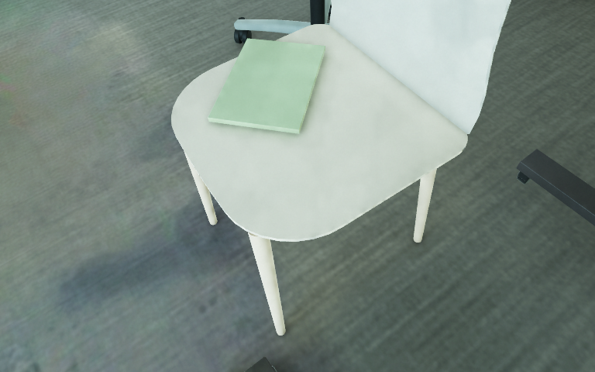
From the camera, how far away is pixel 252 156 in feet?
2.278

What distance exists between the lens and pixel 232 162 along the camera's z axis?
0.689 meters

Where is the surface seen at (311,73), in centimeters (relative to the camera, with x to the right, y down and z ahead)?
(2.8, -21.9, 78.9)

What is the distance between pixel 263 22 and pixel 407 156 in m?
0.972

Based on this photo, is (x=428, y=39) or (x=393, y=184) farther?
(x=428, y=39)

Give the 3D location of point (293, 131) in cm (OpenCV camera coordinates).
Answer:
(-0.7, -9.6, 71.1)

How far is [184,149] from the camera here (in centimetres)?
71.2

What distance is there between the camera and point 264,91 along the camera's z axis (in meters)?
0.766

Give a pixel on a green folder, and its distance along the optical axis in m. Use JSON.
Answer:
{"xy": [282, 90], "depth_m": 0.766}

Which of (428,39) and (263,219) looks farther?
(428,39)

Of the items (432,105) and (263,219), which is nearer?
(263,219)

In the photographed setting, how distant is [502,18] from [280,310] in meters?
0.640

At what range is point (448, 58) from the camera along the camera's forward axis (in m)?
0.661

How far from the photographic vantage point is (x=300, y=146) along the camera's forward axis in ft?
2.297

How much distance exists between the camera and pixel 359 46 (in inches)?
33.29

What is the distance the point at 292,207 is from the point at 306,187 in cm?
4.3

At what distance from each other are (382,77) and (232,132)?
311 mm

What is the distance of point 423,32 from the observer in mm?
692

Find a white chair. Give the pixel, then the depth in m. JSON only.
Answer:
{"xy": [409, 94], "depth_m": 0.760}
